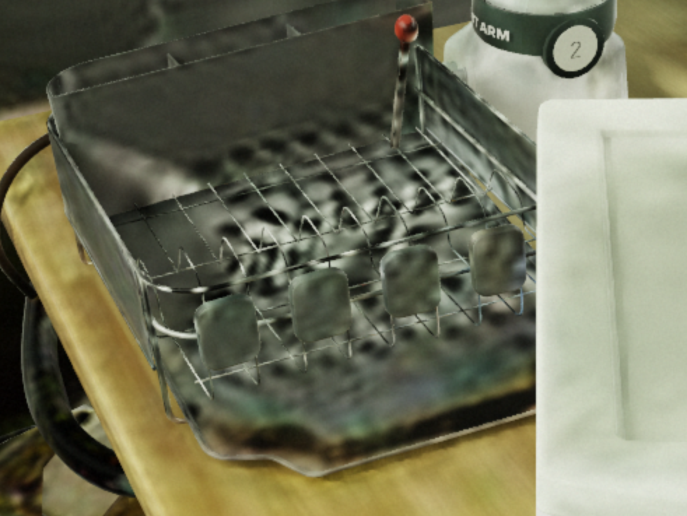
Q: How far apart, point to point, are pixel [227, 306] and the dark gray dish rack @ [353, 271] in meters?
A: 0.24
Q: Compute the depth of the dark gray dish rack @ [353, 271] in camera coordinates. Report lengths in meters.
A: 1.26
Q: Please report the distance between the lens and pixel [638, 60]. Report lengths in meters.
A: 1.60
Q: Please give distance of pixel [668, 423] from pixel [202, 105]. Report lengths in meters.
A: 0.75
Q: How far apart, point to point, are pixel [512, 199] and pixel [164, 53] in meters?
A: 0.31
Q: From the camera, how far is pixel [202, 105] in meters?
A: 1.31
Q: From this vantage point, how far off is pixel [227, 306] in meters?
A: 1.03
